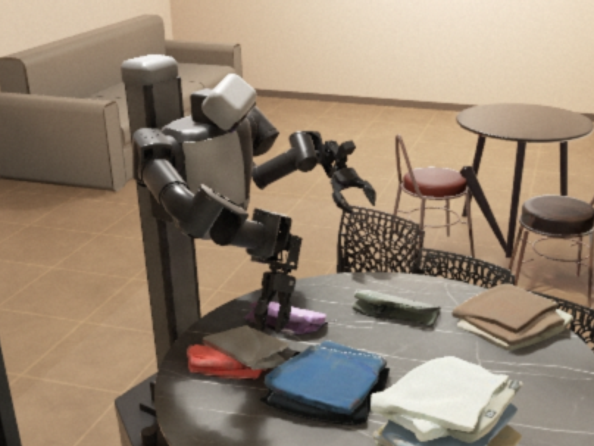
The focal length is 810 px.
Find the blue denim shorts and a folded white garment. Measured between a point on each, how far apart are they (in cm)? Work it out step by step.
Blue denim shorts: at (324, 387), depth: about 208.6 cm
Folded white garment: at (459, 390), depth: about 187.7 cm
Gap across the image: about 31.9 cm
Depth gap = 208.6 - 187.7 = 20.9 cm
Straight-line distance = sqrt(gap across the image^2 + depth gap^2) = sqrt(31.9^2 + 20.9^2) = 38.1 cm
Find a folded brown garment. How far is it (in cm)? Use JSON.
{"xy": [481, 311], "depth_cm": 246.5}
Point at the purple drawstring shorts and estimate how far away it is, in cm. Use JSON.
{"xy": [299, 317], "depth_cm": 240.0}
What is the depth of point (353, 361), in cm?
220.1
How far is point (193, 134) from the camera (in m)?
2.242
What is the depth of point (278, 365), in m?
2.193
